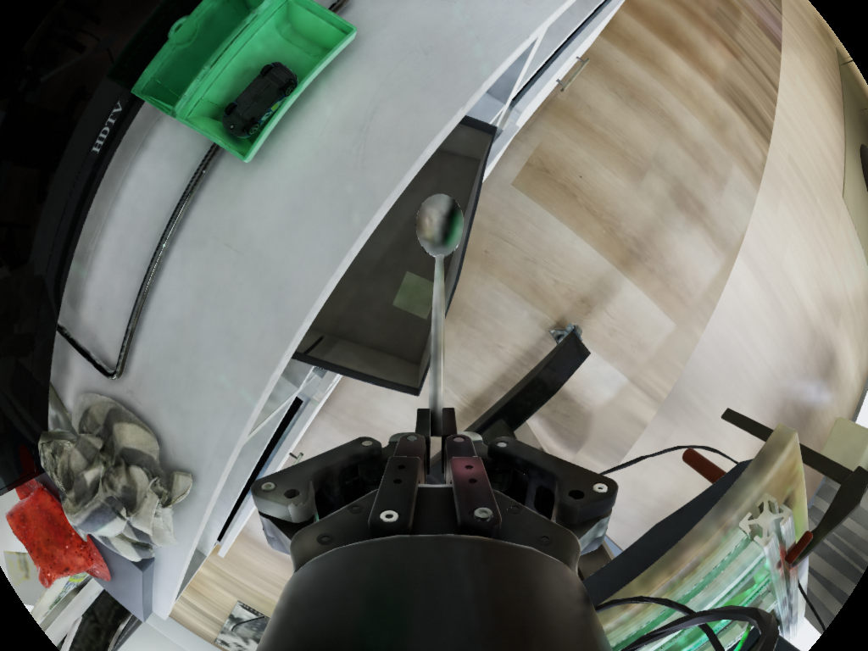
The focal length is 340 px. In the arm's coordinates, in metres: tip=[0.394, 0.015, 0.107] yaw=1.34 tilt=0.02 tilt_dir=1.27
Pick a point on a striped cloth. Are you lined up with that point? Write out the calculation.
Striped cloth: pixel (122, 445)
Going straight down, the gripper lands at: (431, 357)
Error right in the picture ≈ -0.314 m
Error up in the picture ≈ -0.072 m
Picture right, in the arm's axes = (cos(yaw), sin(yaw)) = (cos(1.34), sin(1.34)) = (0.229, 0.973)
Picture up, in the arm's axes = (-sin(yaw), cos(yaw)) = (-0.973, 0.229)
Move = error right × picture right + error up × picture up = -0.314 × (0.229, 0.973) + (-0.072) × (-0.973, 0.229) = (-0.002, -0.322) m
Goal = tip + move = (0.394, 0.015) + (-0.002, -0.322) = (0.392, -0.307) m
Length of the move = √((-0.002)² + (-0.322)²) = 0.322 m
Lined up (within 0.02 m)? 0.322 ≥ 0.02, so no
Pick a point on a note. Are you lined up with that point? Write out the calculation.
Note: pixel (413, 293)
Going straight down, the gripper lands at: (431, 357)
Error right in the picture ≈ -0.023 m
Error up in the picture ≈ 0.060 m
Picture right, in the arm's axes = (cos(yaw), sin(yaw)) = (cos(1.34), sin(1.34)) = (0.229, 0.973)
Picture up, in the arm's axes = (-sin(yaw), cos(yaw)) = (-0.973, 0.229)
Move = error right × picture right + error up × picture up = -0.023 × (0.229, 0.973) + 0.060 × (-0.973, 0.229) = (-0.064, -0.009) m
Goal = tip + move = (0.394, 0.015) + (-0.064, -0.009) = (0.330, 0.006) m
Length of the move = √((-0.064)² + (-0.009)²) = 0.065 m
Lined up (within 0.02 m)? 0.065 ≥ 0.02, so no
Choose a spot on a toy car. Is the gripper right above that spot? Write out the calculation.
Toy car: pixel (271, 86)
Going straight down, the gripper lands at: (431, 357)
Error right in the picture ≈ -0.125 m
Error up in the picture ≈ 0.237 m
Picture right, in the arm's axes = (cos(yaw), sin(yaw)) = (cos(1.34), sin(1.34)) = (0.229, 0.973)
Picture up, in the arm's axes = (-sin(yaw), cos(yaw)) = (-0.973, 0.229)
Move = error right × picture right + error up × picture up = -0.125 × (0.229, 0.973) + 0.237 × (-0.973, 0.229) = (-0.259, -0.067) m
Goal = tip + move = (0.394, 0.015) + (-0.259, -0.067) = (0.135, -0.052) m
Length of the move = √((-0.259)² + (-0.067)²) = 0.268 m
Lined up (within 0.02 m)? 0.268 ≥ 0.02, so no
